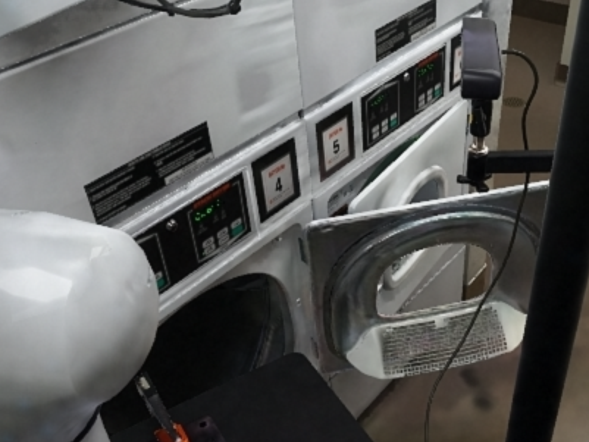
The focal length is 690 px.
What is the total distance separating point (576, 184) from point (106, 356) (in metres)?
0.244

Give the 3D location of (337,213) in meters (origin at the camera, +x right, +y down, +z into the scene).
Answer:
(0.098, -0.016, 1.551)

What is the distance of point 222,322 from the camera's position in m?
1.855

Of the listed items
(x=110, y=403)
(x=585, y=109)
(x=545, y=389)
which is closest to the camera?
(x=585, y=109)

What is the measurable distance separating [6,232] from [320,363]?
134.5 cm

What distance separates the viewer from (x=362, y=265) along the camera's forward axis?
1482 mm

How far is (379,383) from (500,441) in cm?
39.2

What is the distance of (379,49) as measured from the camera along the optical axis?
1432mm

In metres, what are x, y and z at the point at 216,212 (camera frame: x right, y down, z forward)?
(-0.134, -0.014, 1.227)

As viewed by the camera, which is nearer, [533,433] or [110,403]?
[533,433]

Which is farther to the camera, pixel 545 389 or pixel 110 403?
pixel 110 403

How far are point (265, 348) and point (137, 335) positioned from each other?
141.0cm

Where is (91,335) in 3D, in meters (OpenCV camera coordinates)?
(-0.100, 0.057, 0.349)

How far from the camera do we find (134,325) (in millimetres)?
369

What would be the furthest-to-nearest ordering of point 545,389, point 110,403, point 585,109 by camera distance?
point 110,403 → point 545,389 → point 585,109

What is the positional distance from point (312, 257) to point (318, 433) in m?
0.707

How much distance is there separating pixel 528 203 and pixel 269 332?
71.5cm

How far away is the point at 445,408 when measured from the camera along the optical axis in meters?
2.059

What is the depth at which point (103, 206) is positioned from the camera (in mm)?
1042

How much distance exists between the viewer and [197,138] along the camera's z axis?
44.70 inches

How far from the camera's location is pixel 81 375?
1.155 ft

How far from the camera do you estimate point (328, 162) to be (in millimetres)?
1428
